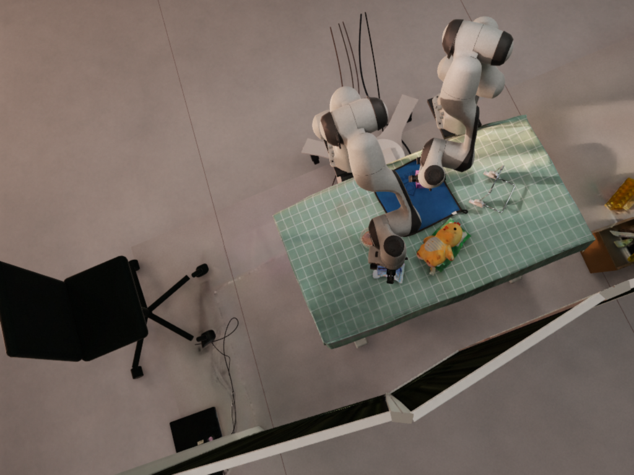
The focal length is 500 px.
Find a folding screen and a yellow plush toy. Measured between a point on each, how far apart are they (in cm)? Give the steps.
Folding screen: pixel (445, 384), depth ≈ 118.0 cm
Yellow plush toy: pixel (438, 250), depth ≈ 198.0 cm
Offset in the image plane ≈ 34.0 cm
Depth offset = 198.0 - 118.0 = 80.0 cm
Straight-line distance = √(offset in the image plane² + depth offset²) = √(34.0² + 80.0²) = 86.9 cm
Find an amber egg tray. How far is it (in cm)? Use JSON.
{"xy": [620, 196], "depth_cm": 276.3}
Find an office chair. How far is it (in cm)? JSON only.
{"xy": [62, 315], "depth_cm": 236.8}
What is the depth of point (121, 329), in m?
2.409
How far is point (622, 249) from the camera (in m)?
2.572
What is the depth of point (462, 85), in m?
1.566
